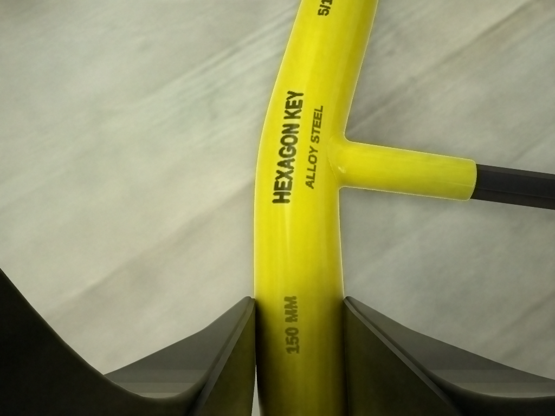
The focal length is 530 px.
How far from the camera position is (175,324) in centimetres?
16.0

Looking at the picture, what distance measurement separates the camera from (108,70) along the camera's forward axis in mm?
171

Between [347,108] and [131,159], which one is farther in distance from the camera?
[131,159]

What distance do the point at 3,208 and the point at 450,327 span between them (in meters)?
0.143

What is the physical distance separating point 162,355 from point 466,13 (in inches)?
6.50

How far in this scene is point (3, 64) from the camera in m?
0.169

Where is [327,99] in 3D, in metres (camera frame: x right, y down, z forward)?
(0.012, -0.026, 0.129)

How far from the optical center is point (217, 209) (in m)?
0.167

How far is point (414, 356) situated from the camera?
69 mm

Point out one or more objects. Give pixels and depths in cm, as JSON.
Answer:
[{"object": "hex key", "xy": [326, 30], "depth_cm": 13.4}]

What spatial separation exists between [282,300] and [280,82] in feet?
0.181

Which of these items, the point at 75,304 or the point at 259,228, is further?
the point at 75,304

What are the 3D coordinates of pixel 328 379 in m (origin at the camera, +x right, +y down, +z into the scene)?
(0.010, 0.035, 0.109)

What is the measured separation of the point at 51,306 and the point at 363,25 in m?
0.120

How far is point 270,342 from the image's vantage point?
0.113 m

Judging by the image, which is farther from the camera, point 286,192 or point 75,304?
point 75,304

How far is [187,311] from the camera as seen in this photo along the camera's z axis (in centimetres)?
16.1

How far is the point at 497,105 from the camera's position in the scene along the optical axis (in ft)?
0.591
